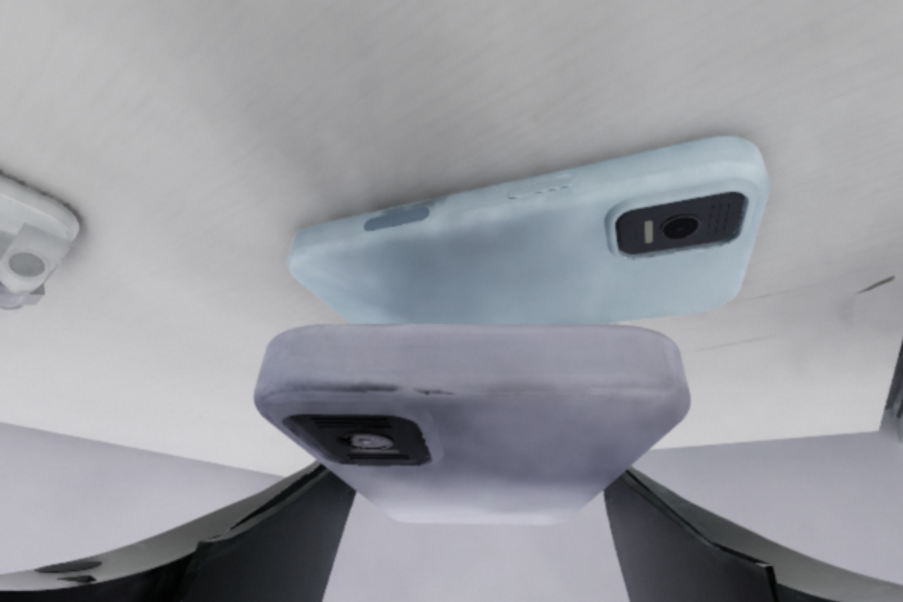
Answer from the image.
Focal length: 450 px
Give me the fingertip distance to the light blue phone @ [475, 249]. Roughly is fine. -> Distance is 0.06 m.
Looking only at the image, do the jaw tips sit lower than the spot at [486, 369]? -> Yes.
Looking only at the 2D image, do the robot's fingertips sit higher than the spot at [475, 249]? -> No.
